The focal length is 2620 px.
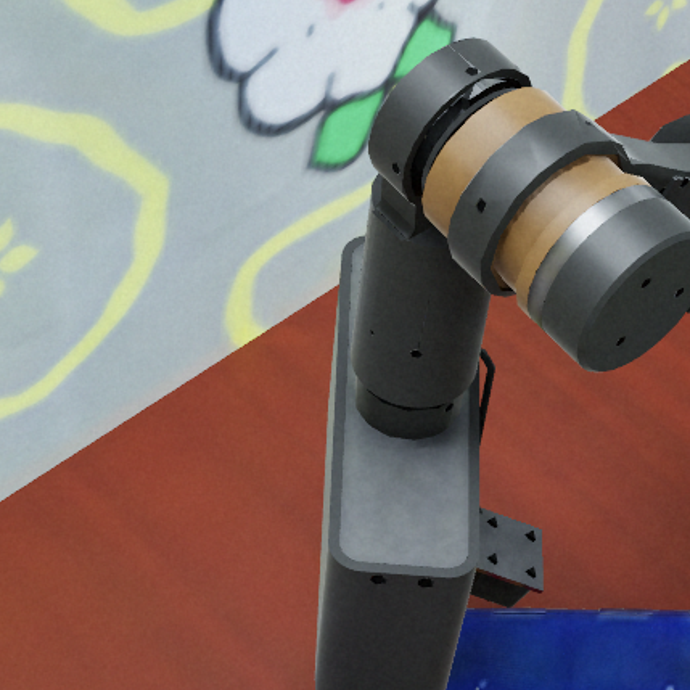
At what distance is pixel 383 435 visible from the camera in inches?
34.02

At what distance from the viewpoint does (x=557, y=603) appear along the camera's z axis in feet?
3.574

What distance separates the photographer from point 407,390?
83.9 centimetres

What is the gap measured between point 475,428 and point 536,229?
0.497 ft

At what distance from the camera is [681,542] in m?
1.106

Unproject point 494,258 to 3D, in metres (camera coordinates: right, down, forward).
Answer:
(0.043, -0.025, 0.745)

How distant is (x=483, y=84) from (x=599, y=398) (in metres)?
0.424

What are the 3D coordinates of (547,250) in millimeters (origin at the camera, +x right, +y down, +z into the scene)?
(56, -26, 725)

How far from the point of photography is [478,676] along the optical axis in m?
1.017

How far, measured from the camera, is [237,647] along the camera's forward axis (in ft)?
3.552

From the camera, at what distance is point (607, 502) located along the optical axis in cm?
112.1

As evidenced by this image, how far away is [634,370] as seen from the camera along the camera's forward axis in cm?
116.7

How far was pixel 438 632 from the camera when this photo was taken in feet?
2.806

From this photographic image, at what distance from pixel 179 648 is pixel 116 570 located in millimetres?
49

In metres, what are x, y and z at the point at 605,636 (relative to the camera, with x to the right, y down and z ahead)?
(0.102, 0.114, 1.026)
